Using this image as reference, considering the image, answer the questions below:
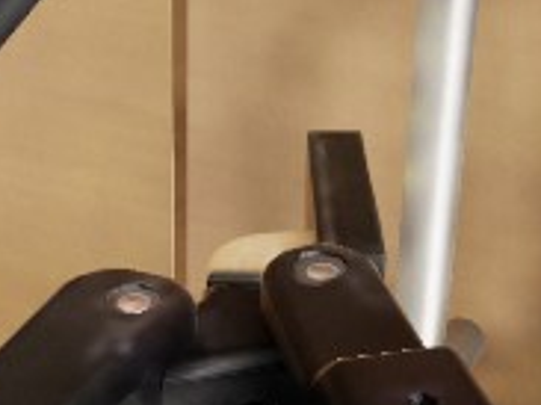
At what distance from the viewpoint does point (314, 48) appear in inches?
9.66

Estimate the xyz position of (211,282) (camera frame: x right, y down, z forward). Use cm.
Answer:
(-0.6, 0.9, 13.6)

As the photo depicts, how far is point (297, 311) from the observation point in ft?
0.383

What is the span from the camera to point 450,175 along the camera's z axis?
0.673 feet

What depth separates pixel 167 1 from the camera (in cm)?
25.7

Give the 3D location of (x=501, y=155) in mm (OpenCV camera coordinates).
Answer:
(43, -9, 236)

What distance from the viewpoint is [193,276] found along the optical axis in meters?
0.279

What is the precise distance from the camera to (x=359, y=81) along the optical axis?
0.244 metres

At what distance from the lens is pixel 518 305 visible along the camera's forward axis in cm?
24.5

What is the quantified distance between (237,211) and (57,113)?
4.7 cm

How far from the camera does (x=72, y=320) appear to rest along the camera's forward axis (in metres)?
0.115

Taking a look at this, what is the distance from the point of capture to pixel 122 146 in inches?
10.82

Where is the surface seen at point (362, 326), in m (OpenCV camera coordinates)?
(0.008, 0.011, 0.115)
